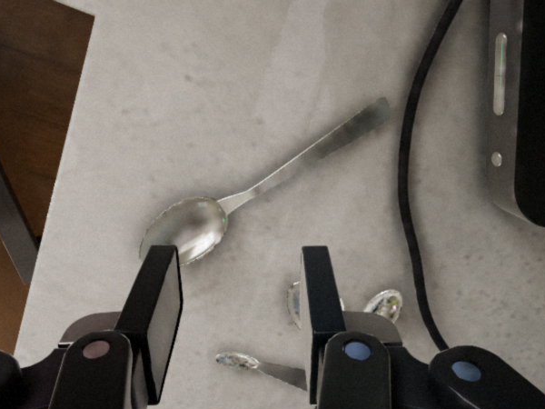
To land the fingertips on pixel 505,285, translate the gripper 17.1 cm right, 10.6 cm down and 14.7 cm forward.
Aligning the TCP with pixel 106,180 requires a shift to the left.
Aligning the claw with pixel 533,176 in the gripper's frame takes 15.0 cm right and 1.5 cm down.
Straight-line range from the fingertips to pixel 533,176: 19.1 cm.
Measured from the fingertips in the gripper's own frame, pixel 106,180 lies 8.1 cm left, 2.0 cm down and 12.4 cm forward.
